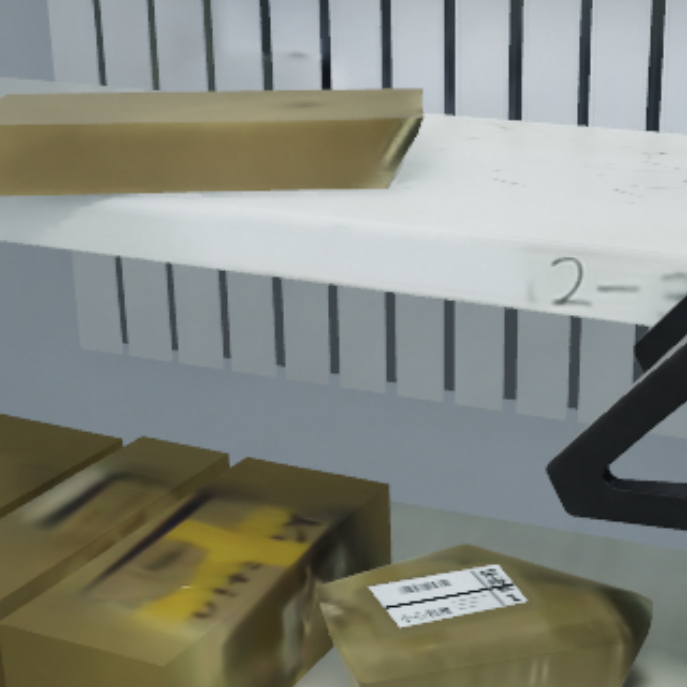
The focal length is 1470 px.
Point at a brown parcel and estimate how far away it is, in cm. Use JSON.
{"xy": [456, 612], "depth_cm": 132.5}
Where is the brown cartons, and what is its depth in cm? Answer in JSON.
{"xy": [220, 557], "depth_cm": 138.8}
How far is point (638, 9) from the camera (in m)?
1.388
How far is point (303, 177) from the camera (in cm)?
118.6
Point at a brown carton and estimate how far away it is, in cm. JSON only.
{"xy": [295, 136], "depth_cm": 119.8}
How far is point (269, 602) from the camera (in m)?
1.347
